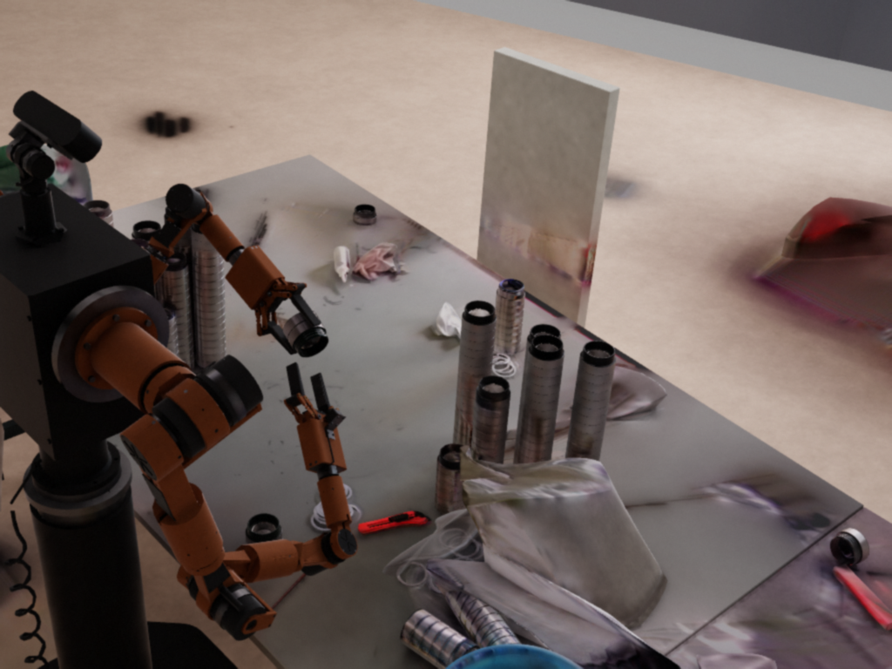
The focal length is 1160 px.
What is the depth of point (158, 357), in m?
1.460
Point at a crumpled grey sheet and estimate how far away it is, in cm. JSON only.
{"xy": [571, 524], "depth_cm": 204.0}
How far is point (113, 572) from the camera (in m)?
1.871
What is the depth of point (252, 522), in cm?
218.8
